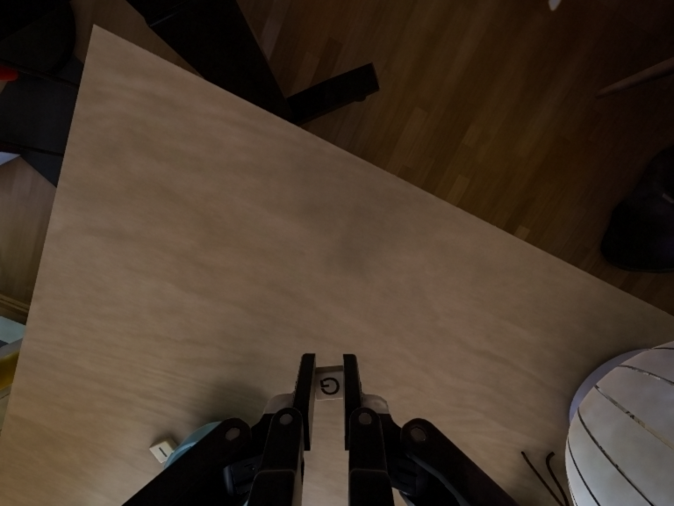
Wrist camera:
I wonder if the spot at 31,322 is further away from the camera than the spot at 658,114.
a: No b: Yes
a
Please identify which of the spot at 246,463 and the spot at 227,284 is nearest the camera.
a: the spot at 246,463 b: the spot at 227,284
a
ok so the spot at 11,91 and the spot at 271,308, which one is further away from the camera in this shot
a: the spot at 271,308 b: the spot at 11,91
b
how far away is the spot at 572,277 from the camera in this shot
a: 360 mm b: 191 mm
b
